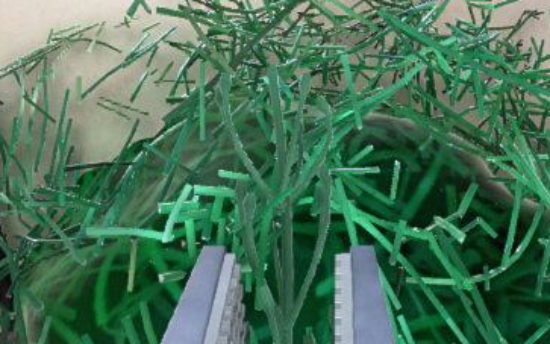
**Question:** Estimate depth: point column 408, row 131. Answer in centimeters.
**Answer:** Roughly 25.5 centimeters from the viewpoint.

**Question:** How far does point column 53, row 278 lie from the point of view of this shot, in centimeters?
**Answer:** Roughly 25.5 centimeters from the viewpoint.

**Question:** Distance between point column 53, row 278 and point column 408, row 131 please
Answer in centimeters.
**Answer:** Close to 14.3 centimeters.

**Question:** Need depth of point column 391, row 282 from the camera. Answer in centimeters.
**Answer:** It's about 21.6 centimeters away.

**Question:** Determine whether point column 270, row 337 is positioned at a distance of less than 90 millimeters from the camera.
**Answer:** no

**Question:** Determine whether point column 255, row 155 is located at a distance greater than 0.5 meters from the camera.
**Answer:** no

